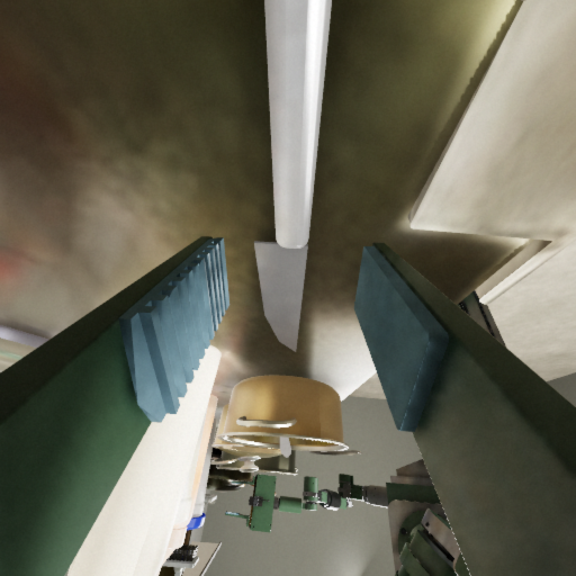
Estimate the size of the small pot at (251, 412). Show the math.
Physical size ≈ 17.6 cm
Edge pixels: (228, 408), (341, 416)
Size in the image = √((341 − 228)² + (416 − 408)²) = 113 px
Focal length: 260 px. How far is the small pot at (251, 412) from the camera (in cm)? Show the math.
Distance from the camera = focal length × physical size ÷ size in the image = 260 × 17.6 ÷ 113 = 40.5 cm
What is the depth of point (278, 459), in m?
0.679
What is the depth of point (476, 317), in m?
0.815
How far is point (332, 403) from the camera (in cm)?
39.7
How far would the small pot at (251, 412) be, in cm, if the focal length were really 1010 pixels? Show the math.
Distance from the camera = focal length × physical size ÷ size in the image = 1010 × 17.6 ÷ 113 = 157.3 cm
